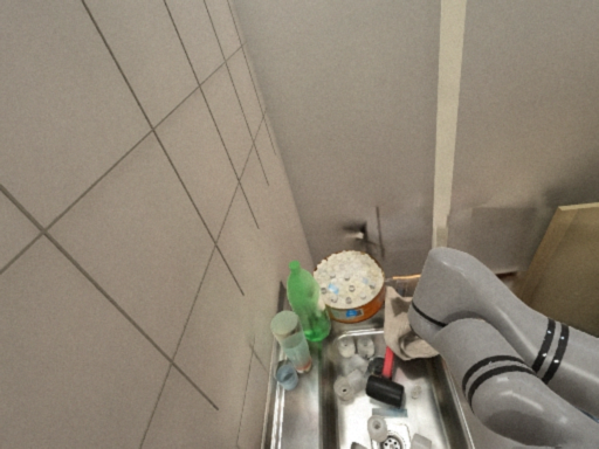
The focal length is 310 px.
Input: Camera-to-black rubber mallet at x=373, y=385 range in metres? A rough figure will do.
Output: 0.85
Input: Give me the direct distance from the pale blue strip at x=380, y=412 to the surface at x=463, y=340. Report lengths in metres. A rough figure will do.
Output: 0.69
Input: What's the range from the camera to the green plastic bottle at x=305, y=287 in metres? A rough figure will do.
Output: 0.79
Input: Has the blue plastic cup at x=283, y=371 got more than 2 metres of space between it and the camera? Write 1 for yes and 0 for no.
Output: 0
